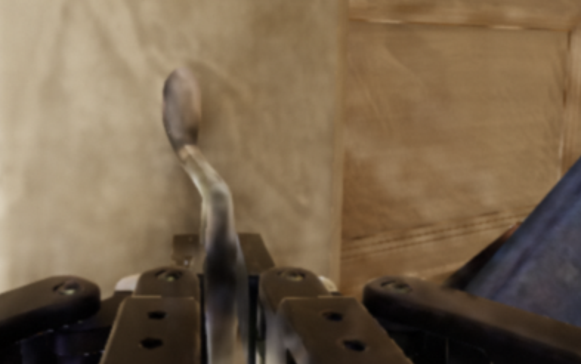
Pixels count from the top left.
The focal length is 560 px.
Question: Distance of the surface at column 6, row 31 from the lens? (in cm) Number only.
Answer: 12.0

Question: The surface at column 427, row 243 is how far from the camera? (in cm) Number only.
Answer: 59.9

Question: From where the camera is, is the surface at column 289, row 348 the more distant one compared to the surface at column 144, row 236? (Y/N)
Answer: N

